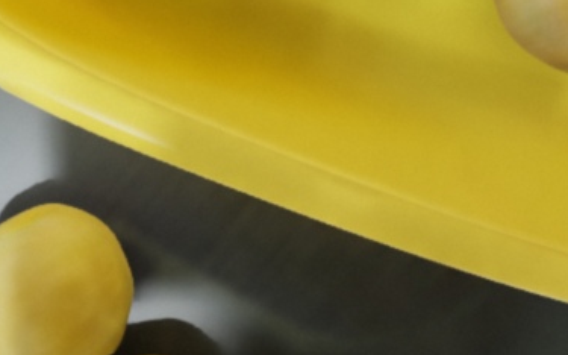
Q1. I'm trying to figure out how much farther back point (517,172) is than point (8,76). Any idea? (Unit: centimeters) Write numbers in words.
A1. eight centimetres

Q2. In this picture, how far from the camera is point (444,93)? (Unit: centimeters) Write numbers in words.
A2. nineteen centimetres

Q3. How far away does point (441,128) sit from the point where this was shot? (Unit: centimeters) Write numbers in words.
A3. seventeen centimetres

